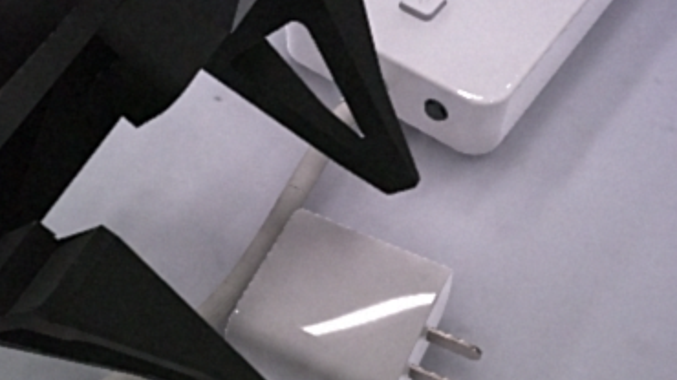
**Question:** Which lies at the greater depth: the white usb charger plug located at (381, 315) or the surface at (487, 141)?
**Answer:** surface at (487, 141)

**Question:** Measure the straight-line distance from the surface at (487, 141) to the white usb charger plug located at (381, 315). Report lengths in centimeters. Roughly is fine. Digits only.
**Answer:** 8

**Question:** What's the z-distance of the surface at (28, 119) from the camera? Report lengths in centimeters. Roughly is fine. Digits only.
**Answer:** 22

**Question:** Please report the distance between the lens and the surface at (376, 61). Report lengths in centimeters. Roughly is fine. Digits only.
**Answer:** 24

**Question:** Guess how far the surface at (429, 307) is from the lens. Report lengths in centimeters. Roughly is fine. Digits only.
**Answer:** 25

